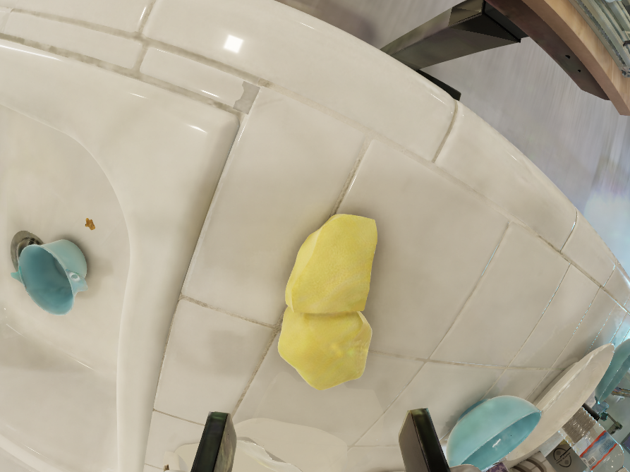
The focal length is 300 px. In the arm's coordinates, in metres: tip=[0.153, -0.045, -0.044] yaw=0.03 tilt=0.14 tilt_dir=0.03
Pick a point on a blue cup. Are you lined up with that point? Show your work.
Blue cup: at (44, 263)
Going straight down, the gripper lands at: (304, 361)
Offset right in the picture ≈ -0.332 m
Offset up in the picture ≈ -0.048 m (as if seen from straight overhead; perspective puts the point's pixel above the landing spot)
Picture right, in the arm's axes = (cos(yaw), sin(yaw)) = (cos(0.03), sin(0.03)) = (1.000, 0.030)
Picture up, in the arm's axes = (-sin(yaw), cos(yaw)) = (-0.030, 1.000)
Move = offset right * picture right + offset up * picture up = -0.332 * (1.000, 0.030) + (-0.048) * (-0.030, 1.000) = (-0.331, -0.058) m
Goal = tip + move = (0.153, -0.045) + (-0.331, -0.058) = (-0.178, -0.103) m
Length of the move = sqrt((-0.331)^2 + (-0.058)^2) = 0.336 m
Lined up (within 0.02 m)? 0.336 >= 0.02, so no
